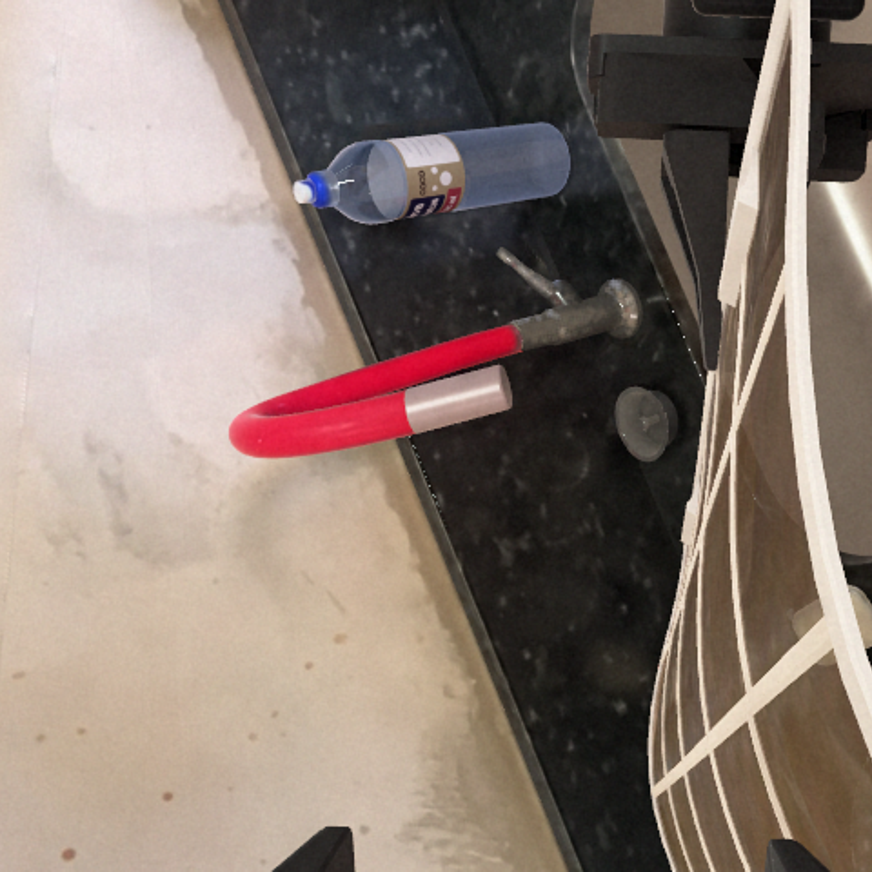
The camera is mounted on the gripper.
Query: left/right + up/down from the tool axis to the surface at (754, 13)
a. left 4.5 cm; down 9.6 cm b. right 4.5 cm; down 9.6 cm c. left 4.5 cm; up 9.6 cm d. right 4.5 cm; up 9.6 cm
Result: d
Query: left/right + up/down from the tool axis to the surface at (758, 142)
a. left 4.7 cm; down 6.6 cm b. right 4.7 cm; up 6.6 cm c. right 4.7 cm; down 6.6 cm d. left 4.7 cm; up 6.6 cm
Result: b
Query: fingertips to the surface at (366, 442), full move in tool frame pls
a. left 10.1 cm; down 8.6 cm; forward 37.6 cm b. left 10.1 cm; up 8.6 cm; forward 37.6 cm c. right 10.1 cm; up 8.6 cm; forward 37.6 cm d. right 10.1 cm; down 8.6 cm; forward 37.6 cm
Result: a
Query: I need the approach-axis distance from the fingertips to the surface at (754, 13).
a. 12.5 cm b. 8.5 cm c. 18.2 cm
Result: c
